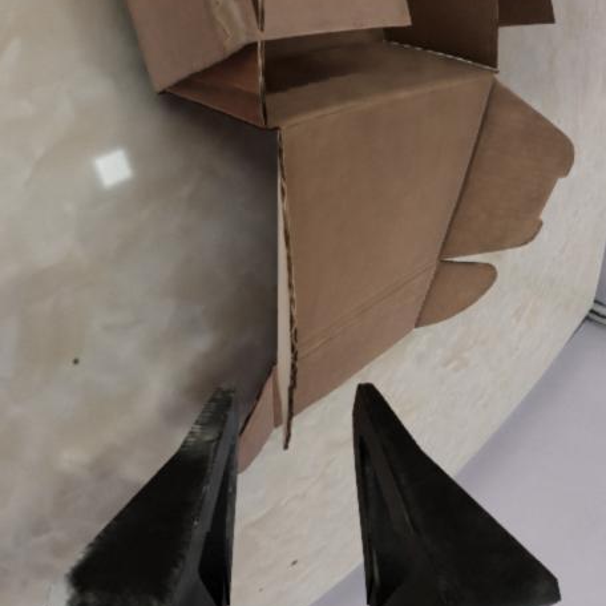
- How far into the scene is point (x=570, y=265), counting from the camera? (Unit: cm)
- 48.1 centimetres
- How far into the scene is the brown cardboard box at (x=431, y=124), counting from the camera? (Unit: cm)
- 13.2 centimetres
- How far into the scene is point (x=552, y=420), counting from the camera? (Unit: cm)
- 55.4 centimetres
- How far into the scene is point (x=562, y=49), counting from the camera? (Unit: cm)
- 30.2 centimetres
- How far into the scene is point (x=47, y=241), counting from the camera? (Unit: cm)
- 13.0 centimetres
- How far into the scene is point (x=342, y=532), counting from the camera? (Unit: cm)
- 34.6 centimetres
